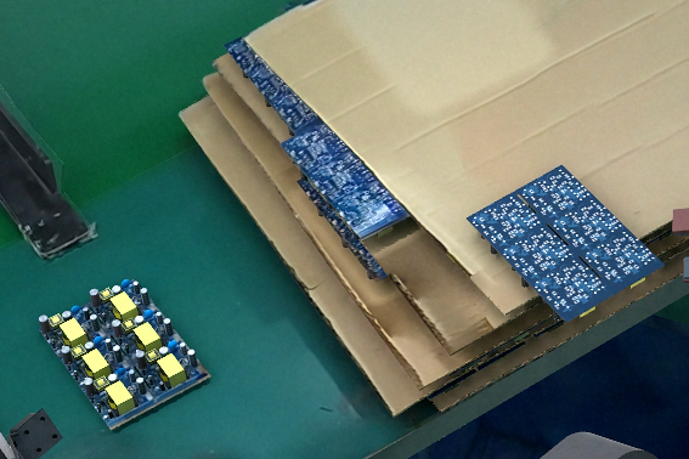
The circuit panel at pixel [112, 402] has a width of 0.09 metres.
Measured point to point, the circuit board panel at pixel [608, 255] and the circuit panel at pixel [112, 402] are 0.42 metres apart.
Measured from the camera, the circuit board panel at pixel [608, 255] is 1.79 metres away.
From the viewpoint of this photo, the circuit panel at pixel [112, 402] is 1.88 metres away.
